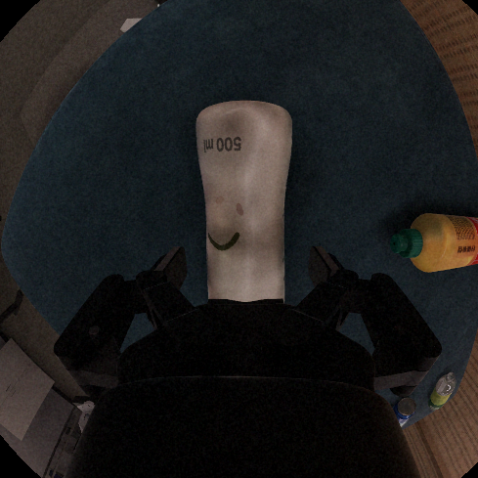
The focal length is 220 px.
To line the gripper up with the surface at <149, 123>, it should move 0.087 m left and 0.104 m up.
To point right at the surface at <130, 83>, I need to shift 0.108 m left and 0.148 m up.
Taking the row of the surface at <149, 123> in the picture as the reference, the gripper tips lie below it.
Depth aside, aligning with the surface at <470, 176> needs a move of 0.285 m right and 0.080 m up.
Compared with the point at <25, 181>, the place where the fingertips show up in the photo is lower.
